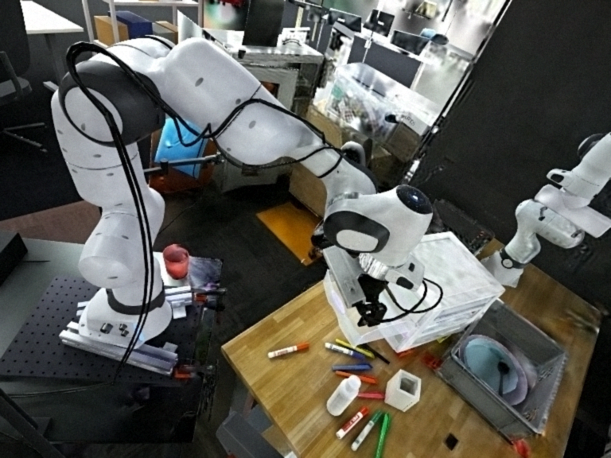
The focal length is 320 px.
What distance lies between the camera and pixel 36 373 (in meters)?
0.797

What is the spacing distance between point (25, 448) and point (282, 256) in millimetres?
1580

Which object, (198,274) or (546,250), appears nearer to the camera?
(198,274)

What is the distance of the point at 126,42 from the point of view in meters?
0.433

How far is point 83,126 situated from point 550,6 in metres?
1.793

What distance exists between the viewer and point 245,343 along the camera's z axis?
100.4cm

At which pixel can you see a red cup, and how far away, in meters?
(180, 264), 1.038 meters

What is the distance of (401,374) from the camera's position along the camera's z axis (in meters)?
0.947

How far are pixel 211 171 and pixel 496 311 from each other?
206.4 cm

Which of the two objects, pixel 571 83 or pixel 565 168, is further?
pixel 565 168

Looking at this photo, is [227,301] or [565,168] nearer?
[565,168]

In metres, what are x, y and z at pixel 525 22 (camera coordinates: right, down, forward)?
(0.971, -0.911, 1.406)

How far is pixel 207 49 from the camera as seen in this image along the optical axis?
0.406 metres

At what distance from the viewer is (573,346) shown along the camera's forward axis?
1.315 meters

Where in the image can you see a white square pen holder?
(398, 394)

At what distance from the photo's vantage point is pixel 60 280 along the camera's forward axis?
38.77 inches

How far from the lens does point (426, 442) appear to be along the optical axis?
91.4 cm

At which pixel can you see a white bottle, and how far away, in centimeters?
(336, 408), 87.8 centimeters

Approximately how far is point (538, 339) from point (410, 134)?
136.1 cm

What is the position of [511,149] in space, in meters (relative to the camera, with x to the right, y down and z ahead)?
(1.041, -0.401, 1.613)
